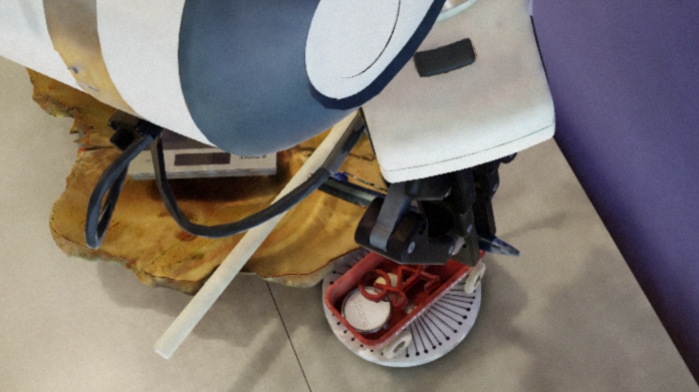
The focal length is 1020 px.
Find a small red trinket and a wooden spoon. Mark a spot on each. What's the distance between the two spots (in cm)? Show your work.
Small red trinket: at (385, 288), depth ≈ 63.0 cm
Wooden spoon: at (256, 237), depth ≈ 62.8 cm
Gap in the image plane ≈ 8.5 cm
Depth gap = 63.0 - 62.8 = 0.2 cm
Distance = √(gap in the image plane² + depth gap²) = √(8.5² + 0.2²) = 8.5 cm
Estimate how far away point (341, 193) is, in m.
0.591
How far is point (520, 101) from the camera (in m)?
0.343
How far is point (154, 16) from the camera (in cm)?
24.7
